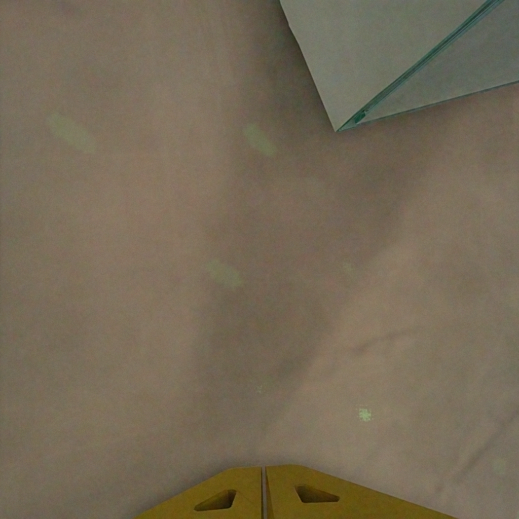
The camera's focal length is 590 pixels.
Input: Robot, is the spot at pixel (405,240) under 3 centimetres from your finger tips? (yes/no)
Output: no
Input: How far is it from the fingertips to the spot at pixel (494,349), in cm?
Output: 6.0 centimetres, roughly.
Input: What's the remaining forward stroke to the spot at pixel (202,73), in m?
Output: Approx. 0.033 metres.
